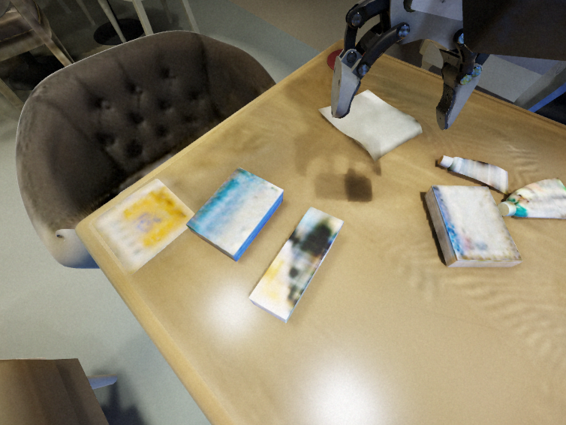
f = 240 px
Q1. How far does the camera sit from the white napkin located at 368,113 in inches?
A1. 16.2 inches

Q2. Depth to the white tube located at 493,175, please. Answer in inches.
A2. 13.4 inches

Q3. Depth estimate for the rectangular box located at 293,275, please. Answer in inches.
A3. 9.7 inches

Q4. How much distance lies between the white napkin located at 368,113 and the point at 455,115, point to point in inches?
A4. 8.3 inches

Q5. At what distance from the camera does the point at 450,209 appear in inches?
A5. 11.7 inches

